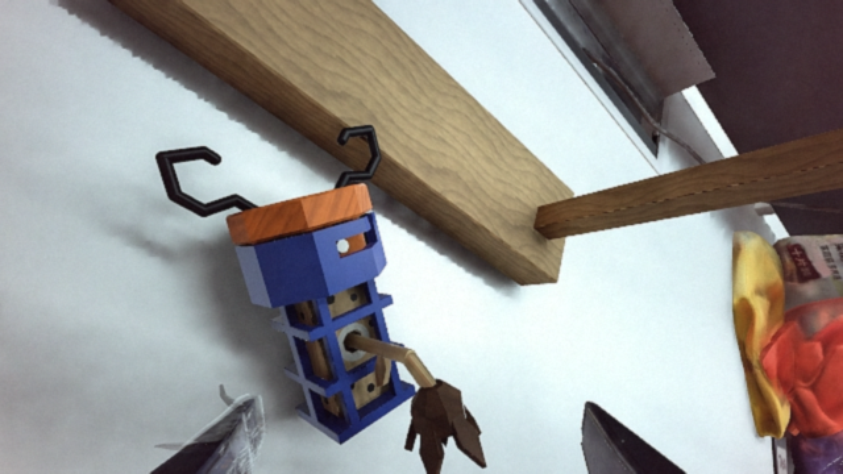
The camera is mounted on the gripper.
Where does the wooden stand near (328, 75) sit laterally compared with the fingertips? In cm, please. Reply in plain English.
The side-to-side move that centers the gripper on the wooden stand near (328, 75) is 4.1 centimeters to the left.
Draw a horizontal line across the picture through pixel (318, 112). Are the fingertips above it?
No.
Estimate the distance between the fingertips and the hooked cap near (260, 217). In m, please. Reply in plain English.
From the fingertips, the distance to the hooked cap near (260, 217) comes to 0.090 meters.
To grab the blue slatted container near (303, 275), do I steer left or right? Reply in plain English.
To reach the blue slatted container near (303, 275), the hand has to go left.
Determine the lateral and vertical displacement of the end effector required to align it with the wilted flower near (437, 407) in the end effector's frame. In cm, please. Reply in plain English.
The in-plane displacement from the gripper axis to the wilted flower near (437, 407) amounts to 0.5 centimeters to the right and 2.5 centimeters down.
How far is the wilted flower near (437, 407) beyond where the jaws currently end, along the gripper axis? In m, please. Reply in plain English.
Ignoring sideways offset, the wilted flower near (437, 407) is ahead of the fingertips along the approach axis by 0.033 meters.
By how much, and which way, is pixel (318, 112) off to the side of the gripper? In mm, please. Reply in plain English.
In the left-right direction, pixel (318, 112) is displaced from the claw by 45 millimeters to the left.
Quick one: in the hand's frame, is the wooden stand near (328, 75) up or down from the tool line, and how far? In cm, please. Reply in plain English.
In the tool frame, the vertical correction needed to align with the wooden stand near (328, 75) is 7.3 centimeters up.
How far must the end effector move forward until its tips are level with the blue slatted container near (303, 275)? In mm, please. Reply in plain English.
In the pointing direction, the distance still to close between the jaws and the blue slatted container near (303, 275) is 61 millimeters.
